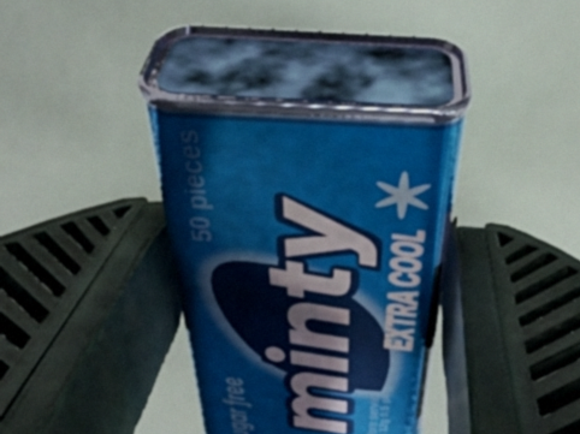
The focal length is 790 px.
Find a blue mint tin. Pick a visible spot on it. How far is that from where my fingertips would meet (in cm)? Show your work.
Where the fingertips would meet: at (315, 266), depth ~ 12.6 cm
Blue mint tin: at (268, 244), depth ~ 10.6 cm
Ahead = object depth - fingertip depth = 10.6 - 12.6 = -2.0 cm
Right of the fingertips ~ -0.4 cm
Down from the fingertips ~ -0.5 cm
Straight-line distance = sqrt(ahead**2 + right**2 + down**2) = sqrt((-2.0)**2 + (-0.4)**2 + (-0.5)**2) = 2.1 cm
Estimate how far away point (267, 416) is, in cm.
13.2
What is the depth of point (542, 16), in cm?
18.8
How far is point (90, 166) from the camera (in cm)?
21.4
